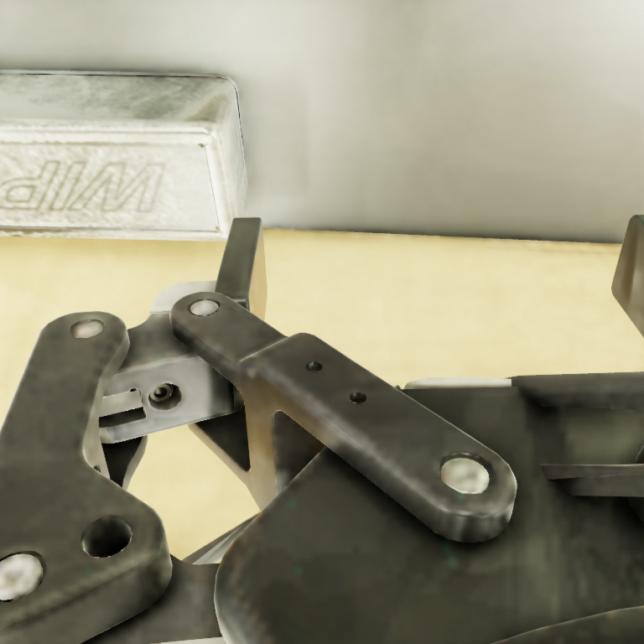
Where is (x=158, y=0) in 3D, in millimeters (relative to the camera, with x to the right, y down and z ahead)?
(-51, -100, 205)

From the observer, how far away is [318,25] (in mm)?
210

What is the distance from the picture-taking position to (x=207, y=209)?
0.232 meters

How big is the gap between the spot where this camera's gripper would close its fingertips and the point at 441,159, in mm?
90

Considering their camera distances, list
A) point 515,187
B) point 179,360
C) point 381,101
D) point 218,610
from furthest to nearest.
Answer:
point 515,187 > point 381,101 > point 179,360 > point 218,610

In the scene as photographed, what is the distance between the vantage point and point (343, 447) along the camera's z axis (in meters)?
0.084

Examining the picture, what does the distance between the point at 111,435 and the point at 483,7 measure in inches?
6.71

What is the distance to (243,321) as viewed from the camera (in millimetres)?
110

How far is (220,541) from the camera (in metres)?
0.124

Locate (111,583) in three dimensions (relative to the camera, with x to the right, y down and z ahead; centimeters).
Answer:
(-2.2, 2.8, 7.0)

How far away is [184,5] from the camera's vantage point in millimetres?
206

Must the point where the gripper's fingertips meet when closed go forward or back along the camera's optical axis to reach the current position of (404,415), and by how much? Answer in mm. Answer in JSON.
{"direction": "back", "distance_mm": 85}

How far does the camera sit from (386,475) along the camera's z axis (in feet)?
0.258

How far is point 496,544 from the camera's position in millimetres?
75

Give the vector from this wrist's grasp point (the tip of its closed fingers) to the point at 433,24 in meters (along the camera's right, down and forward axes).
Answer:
(0.006, -0.070, 0.039)

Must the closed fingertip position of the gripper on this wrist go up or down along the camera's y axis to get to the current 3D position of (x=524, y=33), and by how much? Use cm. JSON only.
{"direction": "up", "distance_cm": 6.8}

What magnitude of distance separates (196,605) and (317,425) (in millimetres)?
26

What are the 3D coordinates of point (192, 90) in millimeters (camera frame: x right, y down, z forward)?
(-42, -76, 216)

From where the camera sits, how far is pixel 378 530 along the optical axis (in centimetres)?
7.7

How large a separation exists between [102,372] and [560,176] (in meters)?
0.208

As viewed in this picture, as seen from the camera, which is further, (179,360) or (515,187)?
(515,187)

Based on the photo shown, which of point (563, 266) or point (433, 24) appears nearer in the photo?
point (433, 24)

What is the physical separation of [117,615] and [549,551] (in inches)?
1.91

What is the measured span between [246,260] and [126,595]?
2.92 inches

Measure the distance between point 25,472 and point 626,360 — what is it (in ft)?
0.701

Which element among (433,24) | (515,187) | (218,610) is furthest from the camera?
(515,187)
